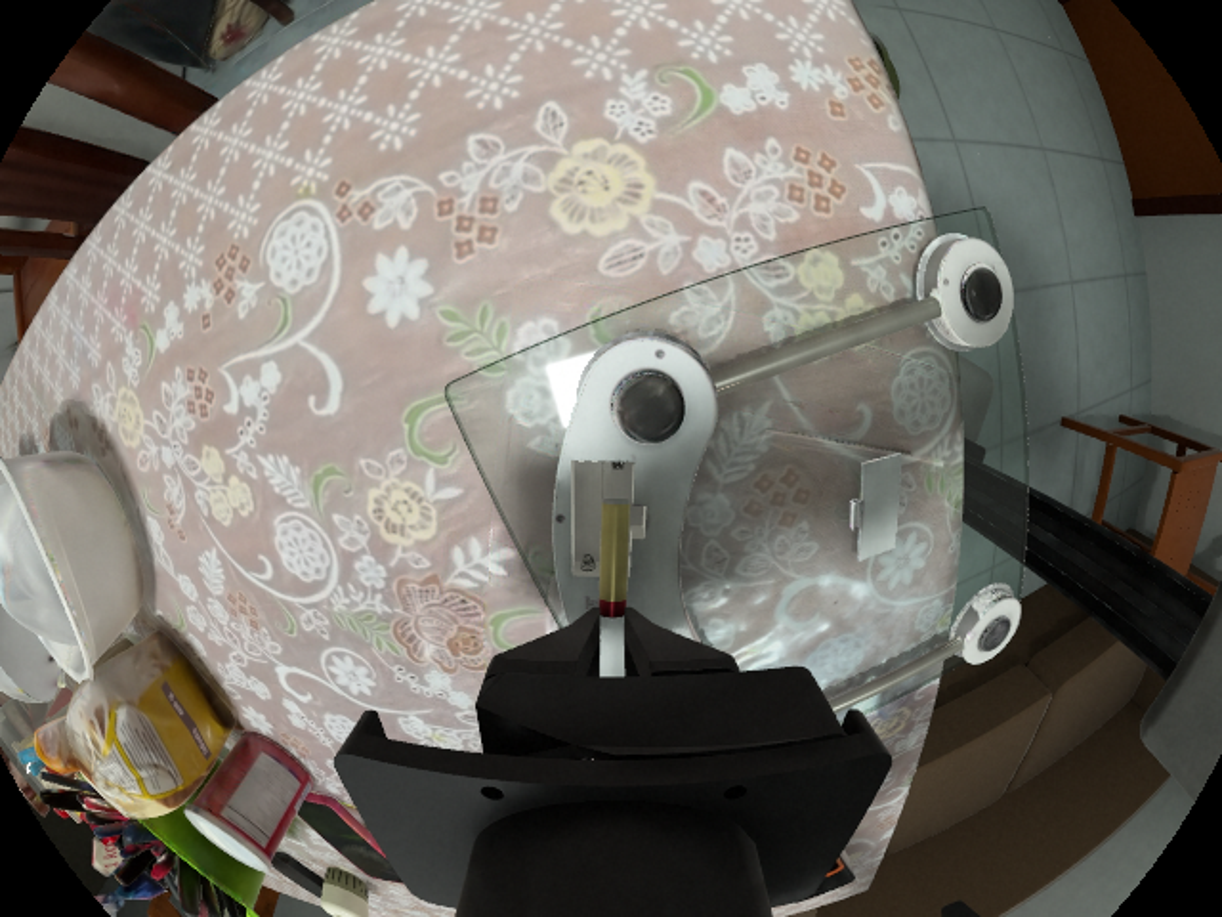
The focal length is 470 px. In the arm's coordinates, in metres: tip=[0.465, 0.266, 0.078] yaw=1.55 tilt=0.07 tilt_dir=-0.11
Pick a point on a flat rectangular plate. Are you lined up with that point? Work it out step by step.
Flat rectangular plate: pixel (883, 488)
Where the gripper would land: (612, 593)
Offset right in the image ~ 0.120 m
Offset up in the image ~ 0.041 m
Image right, in the arm's axes = (cos(yaw), sin(yaw)) = (cos(1.55), sin(1.55)) = (0.021, 1.000)
Image up, in the arm's axes = (-sin(yaw), cos(yaw)) = (-1.000, 0.021)
Move = offset right * image right + offset up * image up = 0.120 * (0.021, 1.000) + 0.041 * (-1.000, 0.021) = (-0.038, 0.121) m
Goal = tip + move = (0.465, 0.266) + (-0.038, 0.121) = (0.427, 0.387) m
Distance to move = sqrt((-0.038)**2 + 0.121**2) = 0.127 m
Lined up (within 0.02 m)? 0.127 >= 0.02, so no
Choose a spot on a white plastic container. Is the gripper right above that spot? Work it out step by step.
White plastic container: pixel (115, 581)
Where the gripper would land: (612, 593)
Offset right in the image ~ -0.334 m
Offset up in the image ~ -0.026 m (as if seen from straight overhead; perspective puts the point's pixel above the landing spot)
Image right, in the arm's axes = (cos(yaw), sin(yaw)) = (cos(1.55), sin(1.55)) = (0.021, 1.000)
Image up, in the arm's axes = (-sin(yaw), cos(yaw)) = (-1.000, 0.021)
Move = offset right * image right + offset up * image up = -0.334 * (0.021, 1.000) + (-0.026) * (-1.000, 0.021) = (0.019, -0.335) m
Goal = tip + move = (0.465, 0.266) + (0.019, -0.335) = (0.484, -0.069) m
Distance to move = sqrt(0.019**2 + (-0.335)**2) = 0.336 m
Lined up (within 0.02 m)? 0.336 >= 0.02, so no
